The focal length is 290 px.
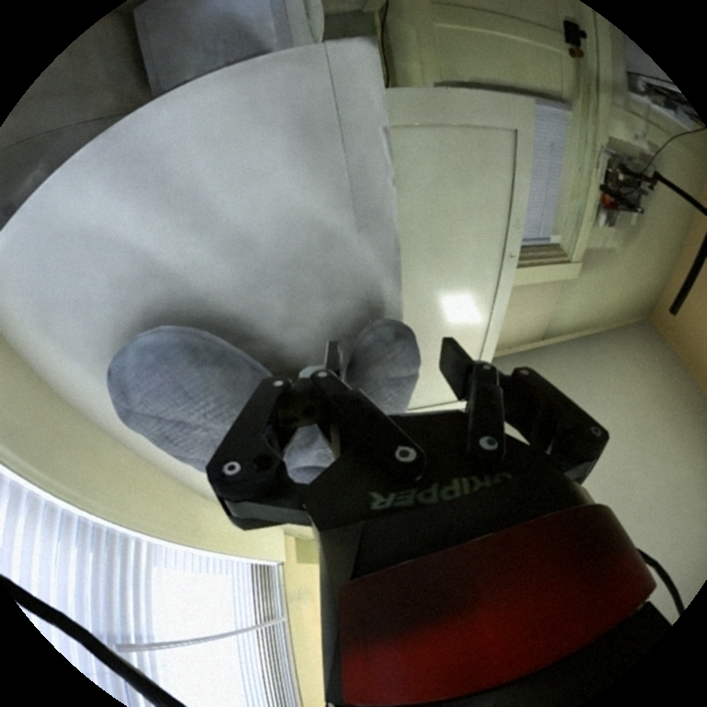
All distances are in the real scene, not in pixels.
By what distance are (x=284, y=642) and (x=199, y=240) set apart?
2.675ft

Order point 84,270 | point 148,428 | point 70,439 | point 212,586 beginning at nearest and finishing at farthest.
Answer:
point 84,270
point 148,428
point 70,439
point 212,586

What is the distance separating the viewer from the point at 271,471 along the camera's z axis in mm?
73

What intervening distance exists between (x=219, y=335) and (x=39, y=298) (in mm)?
141

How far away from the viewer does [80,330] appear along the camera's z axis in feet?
0.439

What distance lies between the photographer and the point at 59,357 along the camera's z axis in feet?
0.474

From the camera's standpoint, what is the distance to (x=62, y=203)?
3.03 inches

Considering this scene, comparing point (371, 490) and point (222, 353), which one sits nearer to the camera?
point (371, 490)

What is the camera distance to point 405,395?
0.172 meters

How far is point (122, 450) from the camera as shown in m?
0.251

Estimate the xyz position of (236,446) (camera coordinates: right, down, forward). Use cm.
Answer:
(-3.6, 2.9, 8.1)

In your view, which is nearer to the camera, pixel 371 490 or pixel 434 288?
pixel 371 490

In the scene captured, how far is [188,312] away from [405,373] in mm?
128

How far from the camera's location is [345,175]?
0.106 metres

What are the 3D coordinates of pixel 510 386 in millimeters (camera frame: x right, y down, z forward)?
(72, 15, 119)

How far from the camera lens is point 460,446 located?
0.083 metres

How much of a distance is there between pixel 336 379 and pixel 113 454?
0.307m
